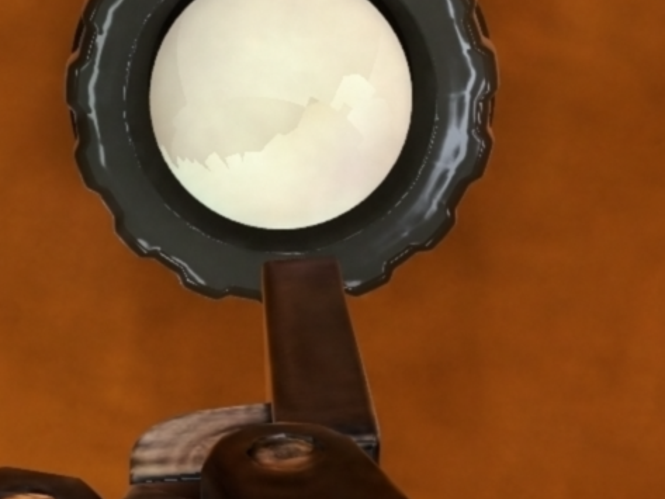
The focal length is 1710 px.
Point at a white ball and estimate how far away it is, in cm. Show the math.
Location: (312, 58)
Endpoints: (150, 98), (411, 98)
Size in the image = 411 - 150 = 261 px
Actual size ≈ 3.4 cm
Distance from the camera = focal length · actual size / size in the image = 1710 · 3.4 / 261 = 22.3 cm
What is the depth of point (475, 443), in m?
0.298
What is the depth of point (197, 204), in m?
0.243
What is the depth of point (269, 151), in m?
0.216
